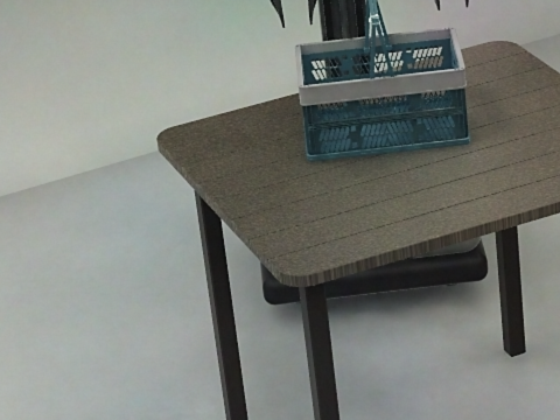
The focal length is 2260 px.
viewer distance to the blue crate at 407,131: 4.07 m
depth of the surface at 37,356: 4.91 m
depth of the surface at 23,292: 5.17 m
the surface at 174,118 distance to camera: 5.95 m
depth to the surface at 410,320: 4.87 m
